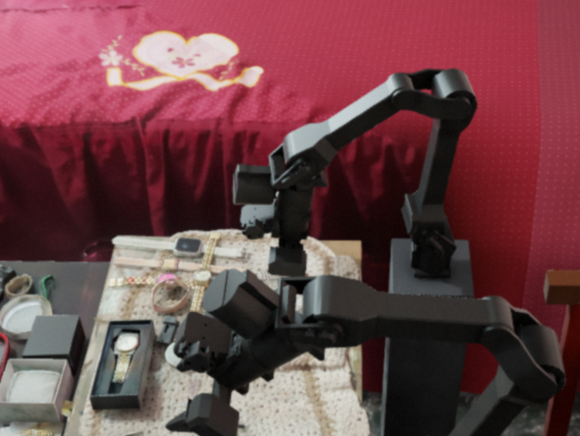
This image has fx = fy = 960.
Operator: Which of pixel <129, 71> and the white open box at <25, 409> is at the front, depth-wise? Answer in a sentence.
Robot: That's the white open box at <25, 409>.
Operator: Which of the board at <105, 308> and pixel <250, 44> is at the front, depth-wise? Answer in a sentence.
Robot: That's the board at <105, 308>.
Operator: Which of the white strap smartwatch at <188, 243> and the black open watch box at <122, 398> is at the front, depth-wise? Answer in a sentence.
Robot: That's the black open watch box.
